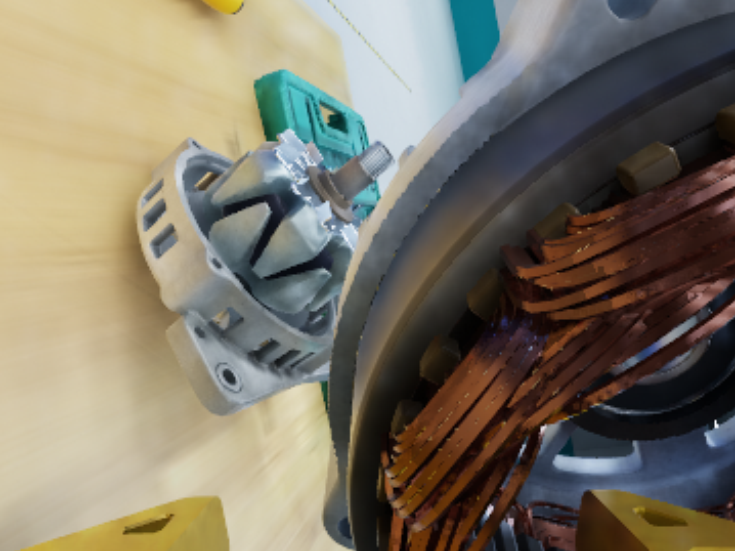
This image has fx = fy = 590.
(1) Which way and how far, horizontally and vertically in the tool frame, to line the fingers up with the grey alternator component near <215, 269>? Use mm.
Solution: 79mm to the left, then 31mm down
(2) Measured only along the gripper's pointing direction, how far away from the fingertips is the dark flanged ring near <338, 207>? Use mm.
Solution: 240mm
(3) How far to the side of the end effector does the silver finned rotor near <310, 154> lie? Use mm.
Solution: 45mm to the left
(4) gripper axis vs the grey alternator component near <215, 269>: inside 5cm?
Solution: no
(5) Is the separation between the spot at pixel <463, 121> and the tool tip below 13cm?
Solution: yes
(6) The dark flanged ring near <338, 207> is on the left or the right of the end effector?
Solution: left
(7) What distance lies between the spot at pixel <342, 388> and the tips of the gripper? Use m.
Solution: 0.023m
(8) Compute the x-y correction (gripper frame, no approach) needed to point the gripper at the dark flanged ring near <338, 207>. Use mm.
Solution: 26mm to the left, then 19mm down
